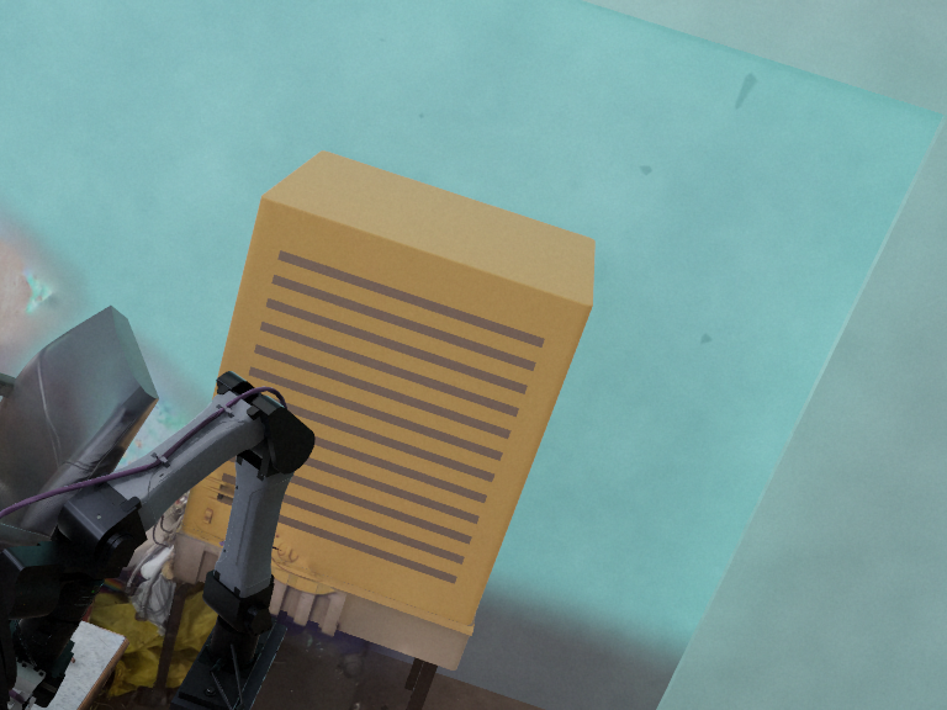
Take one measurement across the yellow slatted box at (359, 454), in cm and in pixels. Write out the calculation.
Actual span ~ 94.1 cm
Endpoints: (303, 627), (446, 191)
Span in the image = sqrt((446 - 303)**2 + (627 - 191)**2) = 459 px
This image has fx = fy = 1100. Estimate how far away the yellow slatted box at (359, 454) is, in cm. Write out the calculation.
Distance from the camera = focal length * actual span / span in the image = 1100 * 94.1 / 459 = 225.5 cm
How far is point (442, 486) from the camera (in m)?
2.106
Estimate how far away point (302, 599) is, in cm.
224.1
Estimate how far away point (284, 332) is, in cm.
205.1
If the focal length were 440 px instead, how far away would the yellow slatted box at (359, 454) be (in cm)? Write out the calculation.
Distance from the camera = focal length * actual span / span in the image = 440 * 94.1 / 459 = 90.2 cm
